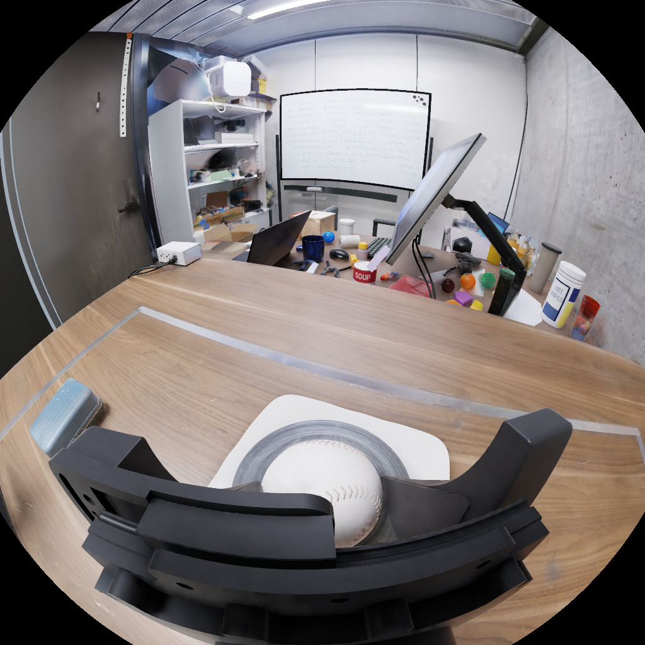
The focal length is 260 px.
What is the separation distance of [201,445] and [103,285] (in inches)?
71.24

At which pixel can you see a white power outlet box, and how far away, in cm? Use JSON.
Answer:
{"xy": [185, 257], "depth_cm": 62.1}

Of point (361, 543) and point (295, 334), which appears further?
point (295, 334)

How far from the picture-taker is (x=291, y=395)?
0.277 m

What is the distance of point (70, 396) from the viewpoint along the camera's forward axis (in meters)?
0.214

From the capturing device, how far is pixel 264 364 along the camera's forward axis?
0.351 metres

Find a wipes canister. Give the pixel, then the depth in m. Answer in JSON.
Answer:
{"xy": [568, 286], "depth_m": 0.542}

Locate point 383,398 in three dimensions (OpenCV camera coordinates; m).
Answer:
(0.076, 0.094, 0.305)

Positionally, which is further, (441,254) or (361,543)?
(441,254)

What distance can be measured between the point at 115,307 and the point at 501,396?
77.5cm

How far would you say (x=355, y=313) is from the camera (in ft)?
1.493

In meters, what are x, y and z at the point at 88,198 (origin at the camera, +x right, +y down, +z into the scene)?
(-1.496, -0.791, 1.023)

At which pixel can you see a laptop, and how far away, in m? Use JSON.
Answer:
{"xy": [285, 237], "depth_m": 0.814}

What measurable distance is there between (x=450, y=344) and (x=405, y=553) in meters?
0.411

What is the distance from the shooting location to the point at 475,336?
0.404 meters

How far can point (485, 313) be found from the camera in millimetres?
464

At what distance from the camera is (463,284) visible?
78.8cm

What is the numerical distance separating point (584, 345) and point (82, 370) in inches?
40.40

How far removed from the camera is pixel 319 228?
43.34 inches

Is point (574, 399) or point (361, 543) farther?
point (574, 399)
